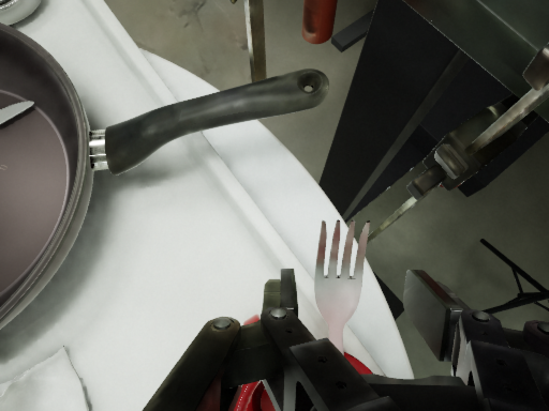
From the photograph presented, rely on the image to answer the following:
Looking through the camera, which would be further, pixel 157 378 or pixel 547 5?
pixel 157 378

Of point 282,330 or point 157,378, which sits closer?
point 282,330

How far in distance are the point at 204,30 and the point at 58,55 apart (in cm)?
105.8

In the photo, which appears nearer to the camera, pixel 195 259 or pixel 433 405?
pixel 433 405

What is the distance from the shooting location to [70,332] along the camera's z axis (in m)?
0.274

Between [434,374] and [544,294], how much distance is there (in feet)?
1.129

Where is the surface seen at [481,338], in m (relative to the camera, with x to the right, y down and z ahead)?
(0.063, 0.041, 0.103)

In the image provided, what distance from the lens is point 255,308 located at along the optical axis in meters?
0.279

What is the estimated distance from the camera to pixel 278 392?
0.355 feet

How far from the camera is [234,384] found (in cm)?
10.7

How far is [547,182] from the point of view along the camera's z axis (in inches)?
43.09

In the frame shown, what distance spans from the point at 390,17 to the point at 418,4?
11.8 cm

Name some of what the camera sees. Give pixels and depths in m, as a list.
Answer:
- frying pan [30,246]: 0.291 m
- knife [14,110]: 0.324 m
- fork [345,297]: 0.176 m

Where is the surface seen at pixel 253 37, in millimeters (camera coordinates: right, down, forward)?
(-19, -153, 309)

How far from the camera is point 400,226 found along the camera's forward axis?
1052mm

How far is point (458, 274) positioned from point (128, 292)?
99.6 centimetres

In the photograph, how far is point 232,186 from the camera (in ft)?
0.941

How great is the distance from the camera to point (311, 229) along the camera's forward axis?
0.997 ft
